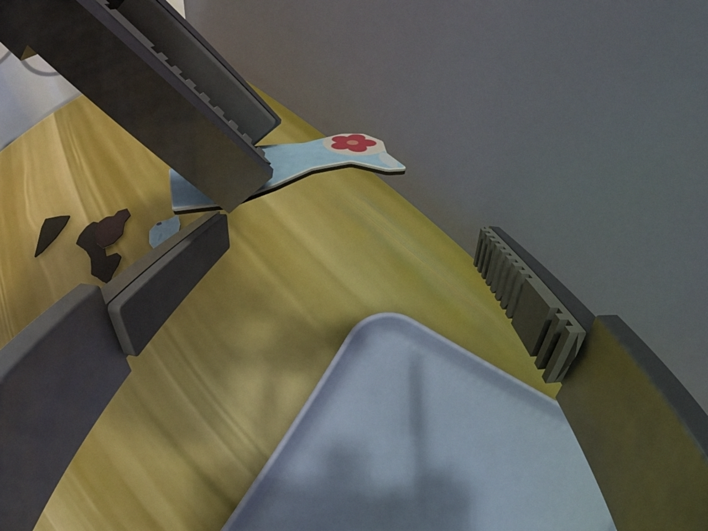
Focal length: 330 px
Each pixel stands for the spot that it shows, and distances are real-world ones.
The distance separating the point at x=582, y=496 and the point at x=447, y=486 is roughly 132 millimetres.
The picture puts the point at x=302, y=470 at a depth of 166 millimetres.
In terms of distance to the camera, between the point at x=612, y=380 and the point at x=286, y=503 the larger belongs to the point at x=286, y=503.
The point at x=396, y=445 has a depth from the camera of 181 millimetres.
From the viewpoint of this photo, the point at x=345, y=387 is 195 millimetres away.
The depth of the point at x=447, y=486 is 171 millimetres.
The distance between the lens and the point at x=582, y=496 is 171 millimetres.
